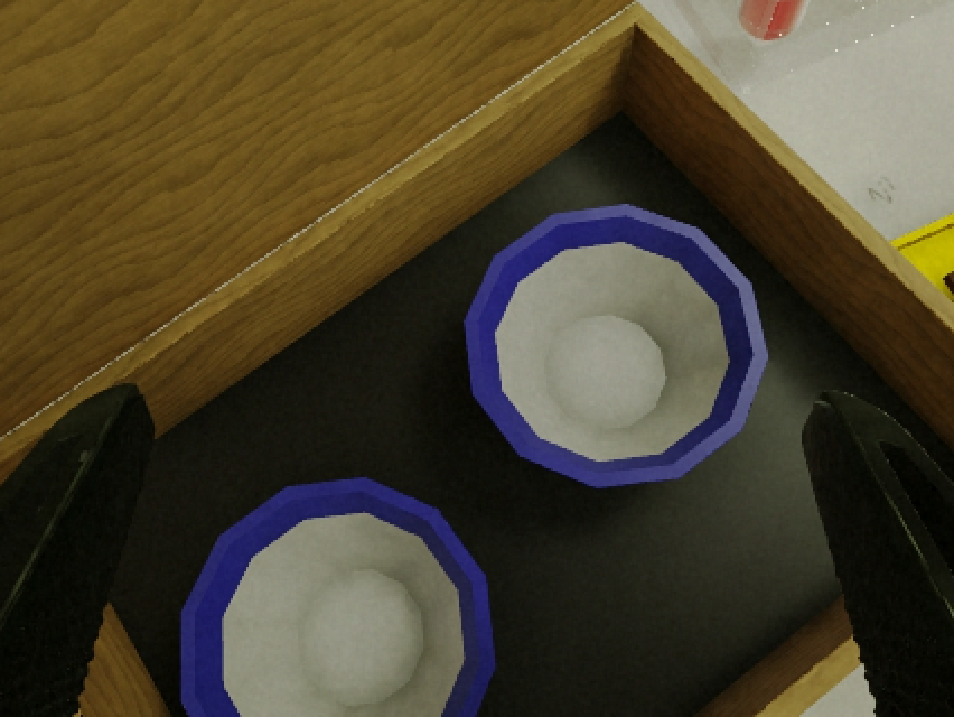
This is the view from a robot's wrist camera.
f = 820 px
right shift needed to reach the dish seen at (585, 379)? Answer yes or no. Yes.
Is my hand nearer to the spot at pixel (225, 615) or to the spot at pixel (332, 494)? The spot at pixel (332, 494).
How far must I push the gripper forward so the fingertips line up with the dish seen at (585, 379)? 104 millimeters.
